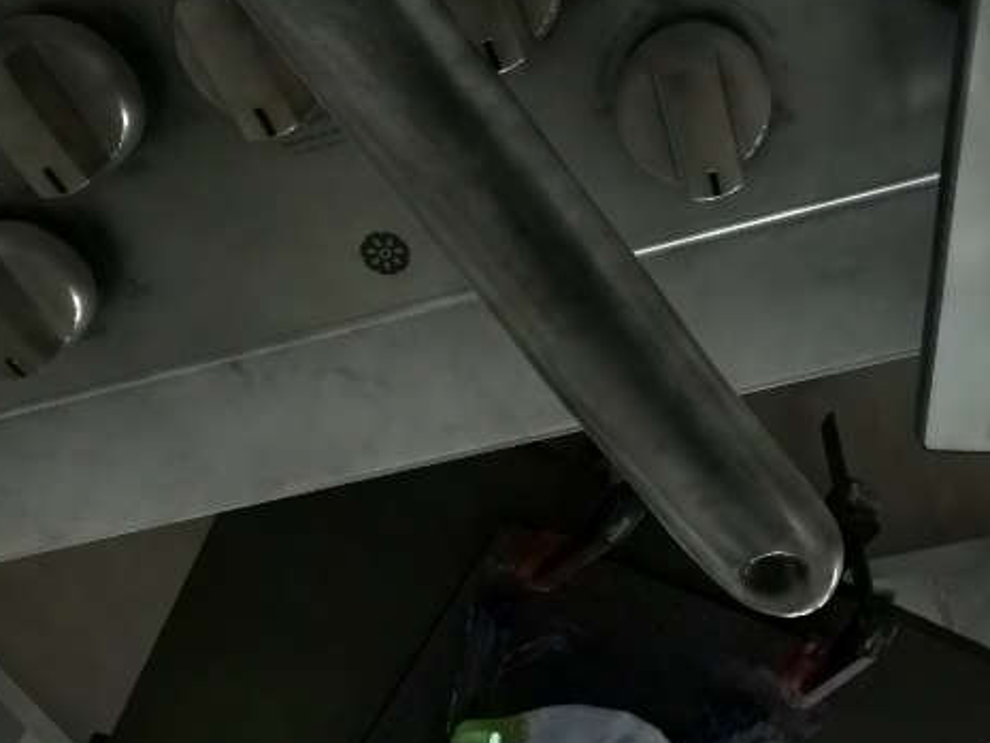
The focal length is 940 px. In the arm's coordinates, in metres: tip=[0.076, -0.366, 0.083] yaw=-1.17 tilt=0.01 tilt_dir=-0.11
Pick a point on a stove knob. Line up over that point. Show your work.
Stove knob: at (101, 111)
Spot straight below the gripper: (600, 438)
Offset right in the image ≈ -0.136 m
Offset up in the image ≈ 0.014 m
Image right, in the arm's axes = (cos(yaw), sin(yaw)) = (cos(-1.17), sin(-1.17)) = (0.390, -0.921)
Image up, in the arm's axes = (-sin(yaw), cos(yaw)) = (0.921, 0.390)
Move = offset right × image right + offset up × image up = -0.136 × (0.390, -0.921) + 0.014 × (0.921, 0.390) = (-0.040, 0.131) m
New position = tip + move = (0.076, -0.366) + (-0.040, 0.131) = (0.036, -0.235) m
Length of the move = √((-0.040)² + 0.131²) = 0.137 m
Lined up before the move (within 0.02 m)? 0.137 ≥ 0.02, so no
